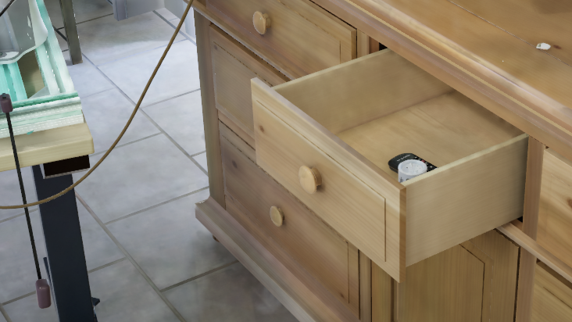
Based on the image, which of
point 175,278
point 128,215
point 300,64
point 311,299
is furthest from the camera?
point 128,215

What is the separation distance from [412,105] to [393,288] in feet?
1.141

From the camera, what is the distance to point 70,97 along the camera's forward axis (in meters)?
1.802

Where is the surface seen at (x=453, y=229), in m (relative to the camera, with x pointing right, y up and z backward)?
(0.237, -0.097, -1.713)

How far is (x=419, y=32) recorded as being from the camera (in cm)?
173.9

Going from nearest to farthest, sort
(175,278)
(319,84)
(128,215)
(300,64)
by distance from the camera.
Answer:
(319,84) < (300,64) < (175,278) < (128,215)

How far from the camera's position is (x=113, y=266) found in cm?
274.5

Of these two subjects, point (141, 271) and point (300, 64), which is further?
point (141, 271)

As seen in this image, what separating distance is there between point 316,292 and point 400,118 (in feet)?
1.852

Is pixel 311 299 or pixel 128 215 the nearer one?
pixel 311 299

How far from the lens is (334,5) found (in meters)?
2.027

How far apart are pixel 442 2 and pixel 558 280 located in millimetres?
441

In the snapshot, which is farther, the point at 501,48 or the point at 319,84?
the point at 319,84

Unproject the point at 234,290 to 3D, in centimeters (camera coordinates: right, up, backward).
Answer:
(-11.2, -28.2, -264.8)

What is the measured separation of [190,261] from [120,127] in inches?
26.28

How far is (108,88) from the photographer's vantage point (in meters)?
3.478

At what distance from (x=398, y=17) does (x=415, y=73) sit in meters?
0.251

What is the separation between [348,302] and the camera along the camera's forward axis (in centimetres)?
231.1

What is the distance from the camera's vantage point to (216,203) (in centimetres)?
276.2

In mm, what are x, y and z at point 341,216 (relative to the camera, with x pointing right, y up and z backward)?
(79, -79, -1739)

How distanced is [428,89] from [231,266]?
84.6cm

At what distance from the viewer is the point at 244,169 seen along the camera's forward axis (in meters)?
2.546

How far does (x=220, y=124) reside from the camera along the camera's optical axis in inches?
102.22
